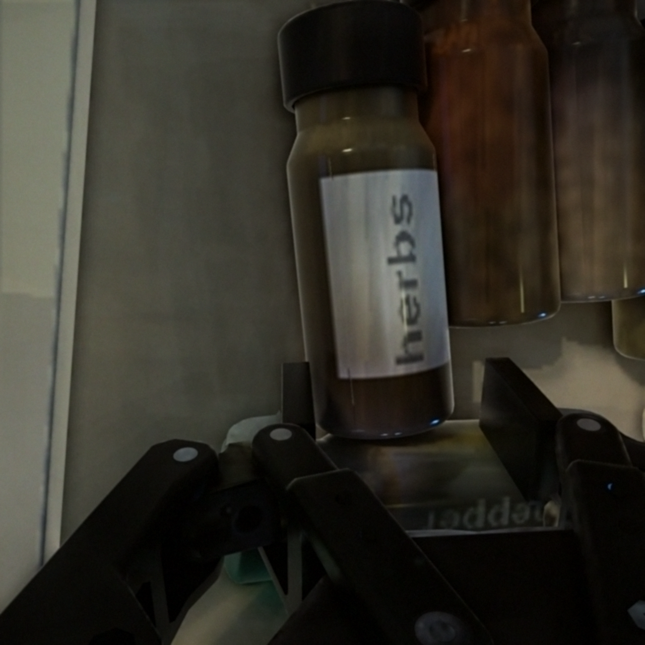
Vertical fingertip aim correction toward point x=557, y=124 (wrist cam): up
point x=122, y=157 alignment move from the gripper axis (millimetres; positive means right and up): [-75, 61]
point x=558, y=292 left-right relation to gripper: right
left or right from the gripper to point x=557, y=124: right
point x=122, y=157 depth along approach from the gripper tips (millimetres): 26
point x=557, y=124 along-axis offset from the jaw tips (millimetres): 32
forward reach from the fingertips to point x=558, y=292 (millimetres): 12
